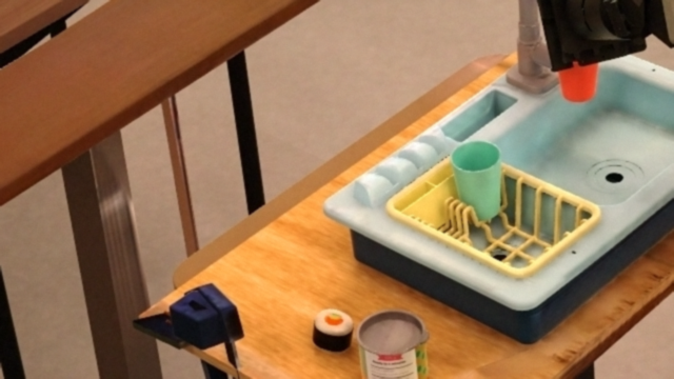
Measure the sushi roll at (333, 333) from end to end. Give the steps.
True size ~ 4.2 cm
Endpoints: (333, 309), (333, 353)
Size in the image = 353 - 309 = 44 px
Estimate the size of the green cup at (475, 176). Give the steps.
True size ~ 7.2 cm
Endpoints: (475, 141), (475, 213)
Size in the image = 213 - 141 = 72 px
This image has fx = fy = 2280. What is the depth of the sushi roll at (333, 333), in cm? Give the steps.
Depth = focal length * true size / size in the image = 2280 * 4.2 / 44 = 217.6 cm
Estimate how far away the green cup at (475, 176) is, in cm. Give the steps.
Depth = focal length * true size / size in the image = 2280 * 7.2 / 72 = 228.0 cm
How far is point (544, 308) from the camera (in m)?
2.17
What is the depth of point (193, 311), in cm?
217.1
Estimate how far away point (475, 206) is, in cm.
226.2
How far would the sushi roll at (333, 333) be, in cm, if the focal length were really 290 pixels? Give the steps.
Depth = focal length * true size / size in the image = 290 * 4.2 / 44 = 27.7 cm
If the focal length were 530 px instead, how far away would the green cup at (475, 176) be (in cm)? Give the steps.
Depth = focal length * true size / size in the image = 530 * 7.2 / 72 = 53.0 cm
